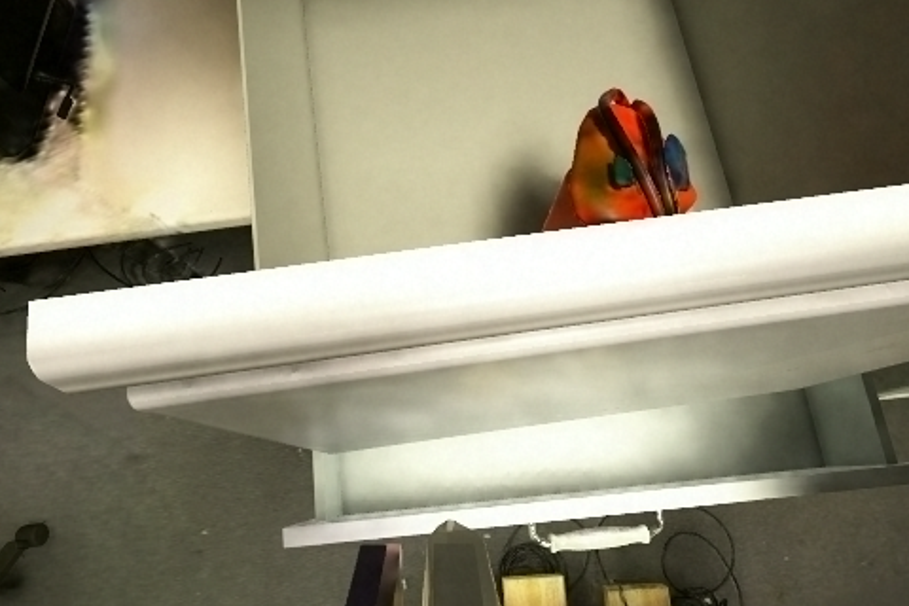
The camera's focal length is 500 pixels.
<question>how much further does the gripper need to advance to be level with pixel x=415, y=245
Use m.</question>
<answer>approximately 0.353 metres</answer>
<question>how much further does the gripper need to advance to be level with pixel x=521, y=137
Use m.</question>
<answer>approximately 0.401 metres</answer>
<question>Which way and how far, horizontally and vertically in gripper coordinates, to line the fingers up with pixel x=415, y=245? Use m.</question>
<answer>0.012 metres left, 0.049 metres up</answer>
